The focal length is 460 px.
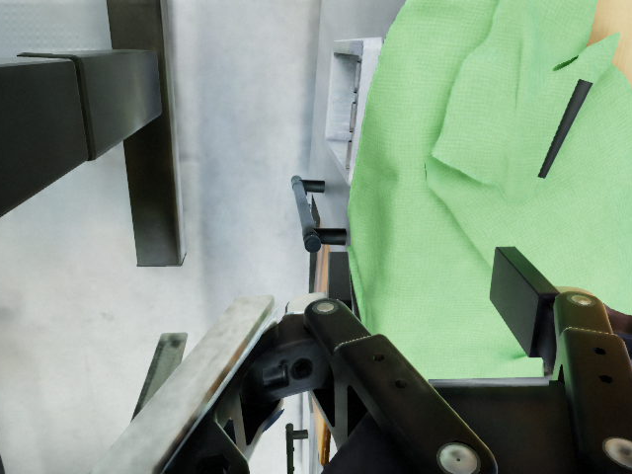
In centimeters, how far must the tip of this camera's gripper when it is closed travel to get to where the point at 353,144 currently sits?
18.5

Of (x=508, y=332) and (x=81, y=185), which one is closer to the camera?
(x=508, y=332)

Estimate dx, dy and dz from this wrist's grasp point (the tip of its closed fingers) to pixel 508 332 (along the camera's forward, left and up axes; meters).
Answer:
(0.103, -0.077, -0.046)

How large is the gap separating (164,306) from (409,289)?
0.72 meters

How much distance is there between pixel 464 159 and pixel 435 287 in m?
0.07

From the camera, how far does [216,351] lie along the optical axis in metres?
0.10

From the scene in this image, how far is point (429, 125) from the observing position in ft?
0.72

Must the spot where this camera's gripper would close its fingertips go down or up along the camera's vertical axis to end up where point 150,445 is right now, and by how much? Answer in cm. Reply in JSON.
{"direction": "down", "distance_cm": 2.3}

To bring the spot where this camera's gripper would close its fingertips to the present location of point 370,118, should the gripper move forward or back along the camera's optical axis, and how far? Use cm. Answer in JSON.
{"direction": "forward", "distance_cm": 6.3}

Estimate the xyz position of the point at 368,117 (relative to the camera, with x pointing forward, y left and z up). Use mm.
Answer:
(234, -27, 61)

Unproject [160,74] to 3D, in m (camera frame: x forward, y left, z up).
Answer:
(0.681, 0.225, 0.236)

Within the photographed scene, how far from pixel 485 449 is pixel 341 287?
0.07 m

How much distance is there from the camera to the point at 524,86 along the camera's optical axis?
0.21m

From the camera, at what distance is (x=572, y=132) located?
22.3cm

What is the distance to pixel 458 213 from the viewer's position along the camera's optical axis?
23.3cm

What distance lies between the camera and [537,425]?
0.08 meters

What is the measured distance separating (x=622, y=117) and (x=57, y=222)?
82.4 cm

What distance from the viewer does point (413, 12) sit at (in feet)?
0.66

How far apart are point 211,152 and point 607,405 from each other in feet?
2.49

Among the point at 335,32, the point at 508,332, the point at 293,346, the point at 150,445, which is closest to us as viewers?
the point at 150,445

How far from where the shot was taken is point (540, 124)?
0.708ft

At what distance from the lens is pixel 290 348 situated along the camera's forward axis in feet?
0.38

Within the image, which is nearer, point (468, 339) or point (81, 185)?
point (468, 339)

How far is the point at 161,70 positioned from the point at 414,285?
57.6cm

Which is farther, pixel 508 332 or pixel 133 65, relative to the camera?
pixel 133 65

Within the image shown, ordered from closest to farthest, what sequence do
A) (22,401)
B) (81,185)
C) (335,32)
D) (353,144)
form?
1. (353,144)
2. (335,32)
3. (81,185)
4. (22,401)

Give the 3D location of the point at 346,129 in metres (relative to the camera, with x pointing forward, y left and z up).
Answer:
(0.471, -0.031, 0.109)
